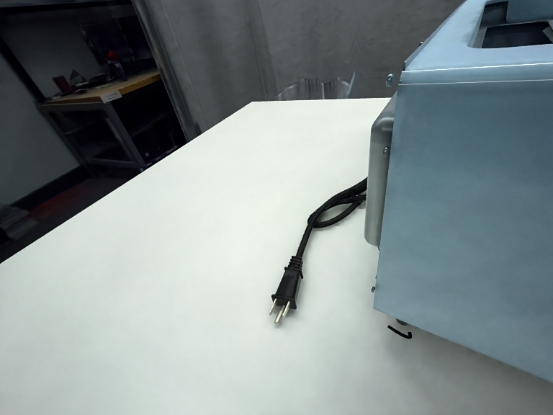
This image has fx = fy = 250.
Operator: In this picture, how far from the camera is the toaster oven power cord at (291, 284)? Reply in plain English.
Robot: Roughly 254 millimetres from the viewpoint.
Operator: Using depth, how far is the toaster oven power cord at (291, 284) from the point at (341, 411)? Reply in plain English.
Robot: Looks like 105 millimetres.
Operator: The point at (258, 202) is how far from the camera? Reply in plain English.
Robot: About 407 millimetres.
Operator: Give me the depth of the point at (428, 318). Reply in plain English.
Robot: Looks like 177 millimetres.
Operator: the depth at the point at (348, 217)? Reply in plain English.
Robot: Roughly 341 millimetres.
Operator: What distance separates the point at (293, 383) from the point at (209, 99)? Reply in plain English.
Robot: It's about 1469 millimetres.
Operator: The point at (209, 99) or the point at (341, 411), which one's closer? Reply in plain English.
Robot: That's the point at (341, 411).
